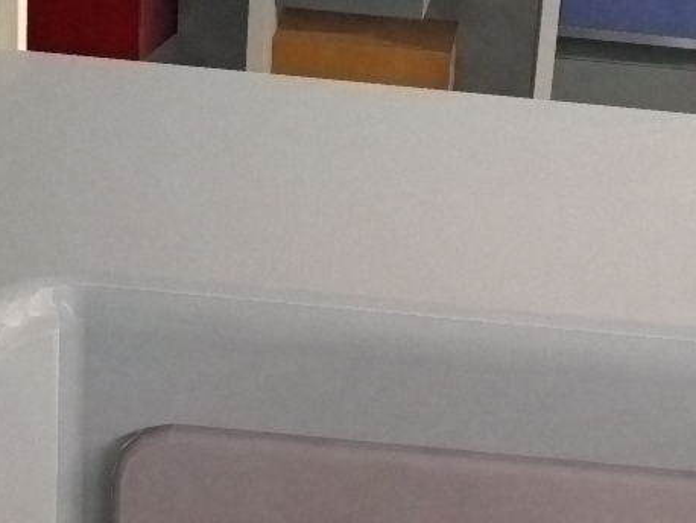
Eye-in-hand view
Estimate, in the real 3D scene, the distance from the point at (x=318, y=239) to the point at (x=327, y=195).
approx. 2.3 centimeters
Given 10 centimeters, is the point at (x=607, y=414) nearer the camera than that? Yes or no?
no
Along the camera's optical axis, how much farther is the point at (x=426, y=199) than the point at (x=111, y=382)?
approx. 4.4 centimeters
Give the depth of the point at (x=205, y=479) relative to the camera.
approx. 18.8 centimeters
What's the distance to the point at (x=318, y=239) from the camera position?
approx. 21.0 centimeters
